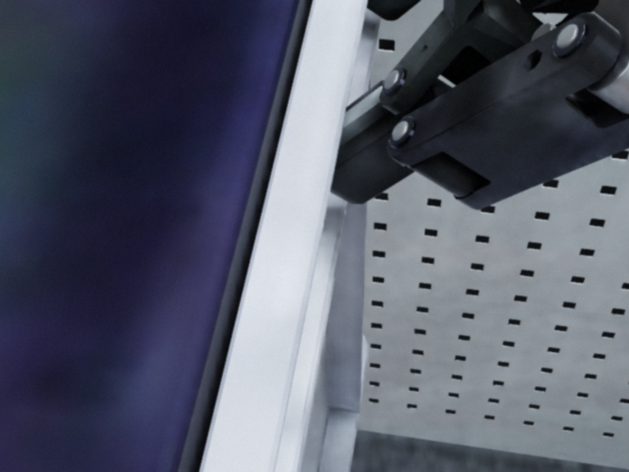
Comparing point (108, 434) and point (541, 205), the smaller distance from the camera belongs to point (108, 434).
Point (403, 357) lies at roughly 37.0 in from the camera.
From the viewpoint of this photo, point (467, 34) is 8.7 in away.
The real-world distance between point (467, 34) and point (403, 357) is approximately 29.0 in.
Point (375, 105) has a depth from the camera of 9.5 in.
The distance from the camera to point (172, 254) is 9.6 in.
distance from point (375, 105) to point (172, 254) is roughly 2.3 in
